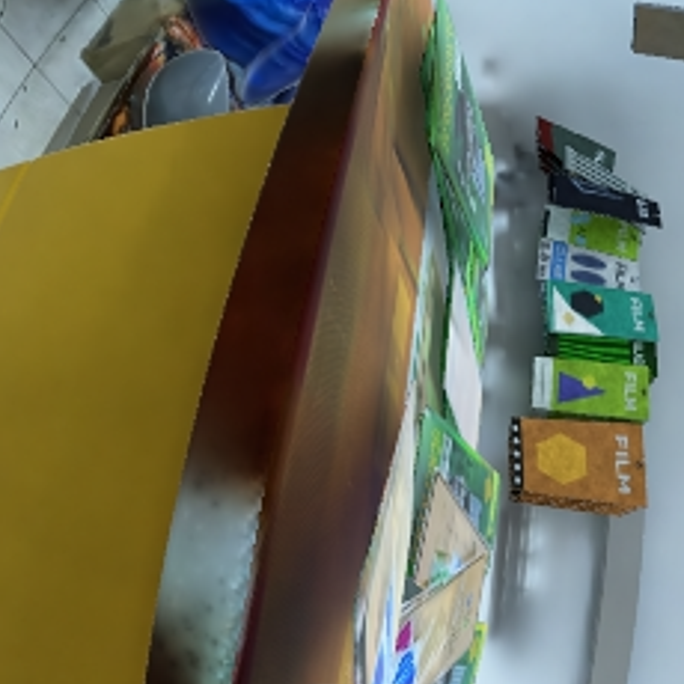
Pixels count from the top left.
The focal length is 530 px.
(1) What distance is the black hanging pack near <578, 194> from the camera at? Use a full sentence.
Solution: The camera is separated from the black hanging pack near <578, 194> by 82.8 cm.
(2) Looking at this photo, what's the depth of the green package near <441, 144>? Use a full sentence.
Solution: Looking through the camera, the green package near <441, 144> is about 21.6 cm away.
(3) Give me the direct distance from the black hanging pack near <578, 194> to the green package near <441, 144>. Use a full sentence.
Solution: The green package near <441, 144> lies at a distance from the black hanging pack near <578, 194> of about 72.9 cm.
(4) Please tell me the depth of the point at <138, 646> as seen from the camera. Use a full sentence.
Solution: From where the picture was taken, the point at <138, 646> is about 21.3 cm away.
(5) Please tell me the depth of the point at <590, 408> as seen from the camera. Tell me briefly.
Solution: The point at <590, 408> is at a depth of 75.1 cm.
